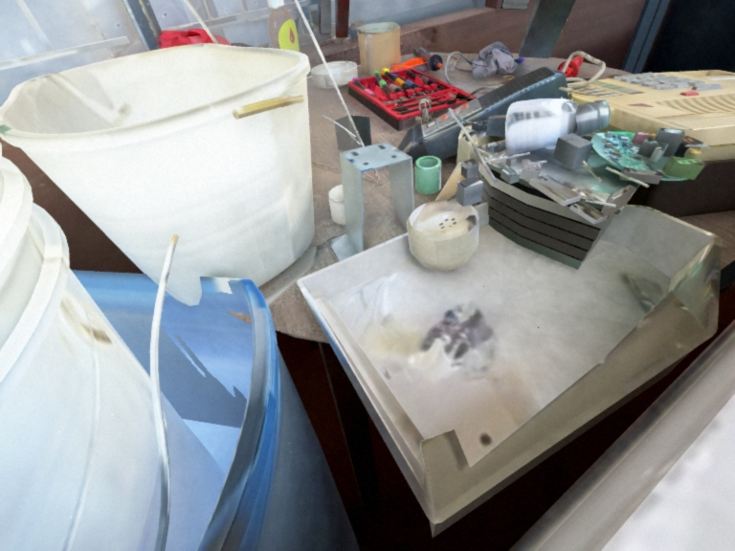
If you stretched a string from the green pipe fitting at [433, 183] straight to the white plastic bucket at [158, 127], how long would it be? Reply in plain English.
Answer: Just about 27.3 cm.
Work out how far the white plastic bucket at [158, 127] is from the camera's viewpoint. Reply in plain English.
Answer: Somewhere near 18.5 cm.
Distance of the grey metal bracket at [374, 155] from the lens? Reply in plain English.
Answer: Close to 29.4 cm.
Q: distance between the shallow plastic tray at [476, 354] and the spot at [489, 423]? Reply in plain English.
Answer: Best guess: 4.7 cm.
